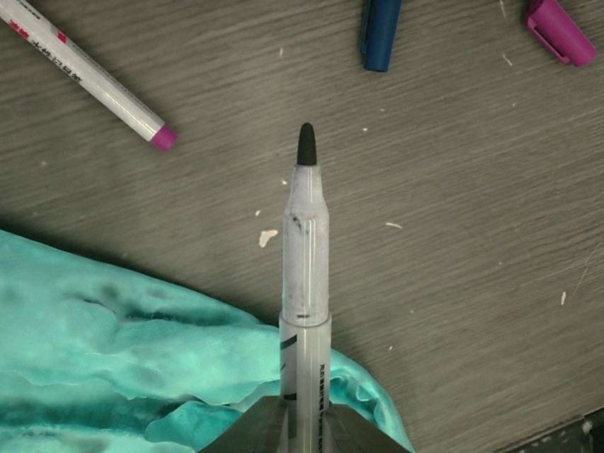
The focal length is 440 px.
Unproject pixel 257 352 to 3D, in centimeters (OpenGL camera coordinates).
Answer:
(-2.0, -5.5, -19.4)

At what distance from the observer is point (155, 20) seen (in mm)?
173

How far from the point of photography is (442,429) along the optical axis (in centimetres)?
27.2

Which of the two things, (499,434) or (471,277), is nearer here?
(471,277)

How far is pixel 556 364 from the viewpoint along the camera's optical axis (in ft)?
0.924

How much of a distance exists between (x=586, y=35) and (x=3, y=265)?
27.9 centimetres

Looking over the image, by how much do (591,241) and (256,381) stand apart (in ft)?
0.678

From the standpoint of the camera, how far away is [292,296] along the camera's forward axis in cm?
8.0

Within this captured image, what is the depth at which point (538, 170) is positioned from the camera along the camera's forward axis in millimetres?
237

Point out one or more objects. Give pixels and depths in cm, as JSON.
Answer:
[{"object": "white pen", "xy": [303, 269], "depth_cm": 7.8}, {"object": "blue pen cap", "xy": [373, 54], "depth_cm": 18.8}, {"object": "purple pen cap", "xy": [553, 18], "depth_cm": 20.2}]

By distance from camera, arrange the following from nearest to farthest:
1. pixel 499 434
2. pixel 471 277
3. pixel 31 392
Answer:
pixel 31 392 → pixel 471 277 → pixel 499 434

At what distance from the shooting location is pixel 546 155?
23.6cm

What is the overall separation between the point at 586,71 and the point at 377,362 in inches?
7.31

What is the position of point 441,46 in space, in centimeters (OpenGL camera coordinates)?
(6.4, 8.3, -20.5)

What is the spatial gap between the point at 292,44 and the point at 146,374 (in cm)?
15.7

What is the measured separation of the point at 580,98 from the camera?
9.12 inches

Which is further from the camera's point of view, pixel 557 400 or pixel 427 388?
pixel 557 400

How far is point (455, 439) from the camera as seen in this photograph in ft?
0.910
